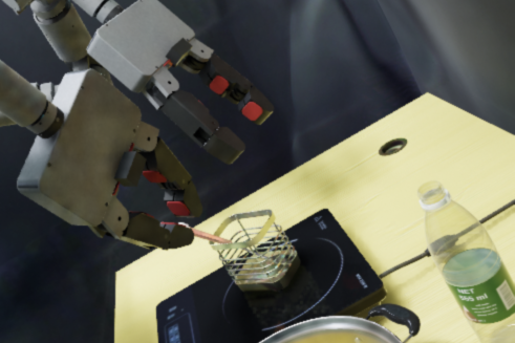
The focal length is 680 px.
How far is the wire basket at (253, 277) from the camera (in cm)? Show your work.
True size ≈ 14.3 cm
Opposite edges: (232, 215), (281, 290)
Size in the image = sqrt((281 - 232)^2 + (290 - 215)^2) = 90 px
Depth = focal length * true size / size in the image = 680 * 14.3 / 90 = 108.0 cm
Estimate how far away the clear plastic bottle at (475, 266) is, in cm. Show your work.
True size ≈ 6.4 cm
Opposite edges: (445, 282), (500, 254)
Size in the image = sqrt((500 - 445)^2 + (282 - 254)^2) = 62 px
Depth = focal length * true size / size in the image = 680 * 6.4 / 62 = 70.2 cm
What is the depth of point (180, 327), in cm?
107.4
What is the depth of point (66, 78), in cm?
87.7
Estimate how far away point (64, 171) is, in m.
0.819
